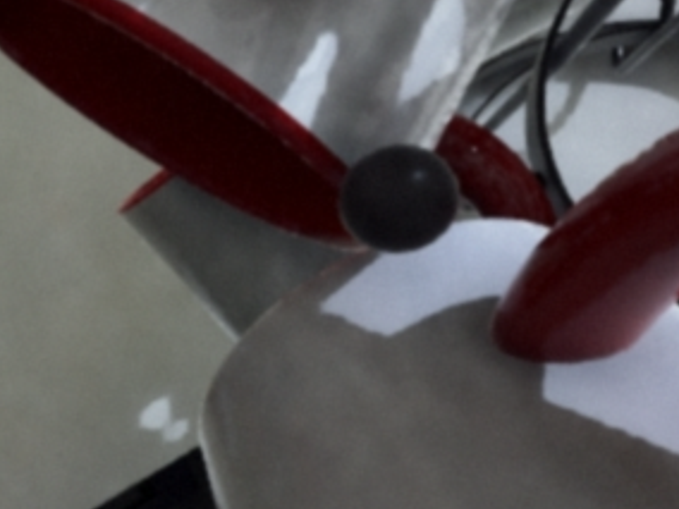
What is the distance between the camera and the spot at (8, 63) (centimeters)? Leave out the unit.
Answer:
38.7
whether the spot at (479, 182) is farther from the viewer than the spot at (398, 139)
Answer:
yes
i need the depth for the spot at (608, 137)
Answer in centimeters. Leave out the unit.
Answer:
34.5
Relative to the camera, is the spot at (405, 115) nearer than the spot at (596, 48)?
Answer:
yes
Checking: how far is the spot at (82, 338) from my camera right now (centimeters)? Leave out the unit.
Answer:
36.0
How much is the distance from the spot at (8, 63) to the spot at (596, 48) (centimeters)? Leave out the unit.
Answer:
37.7
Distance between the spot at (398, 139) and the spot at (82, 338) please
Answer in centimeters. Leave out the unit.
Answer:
34.6
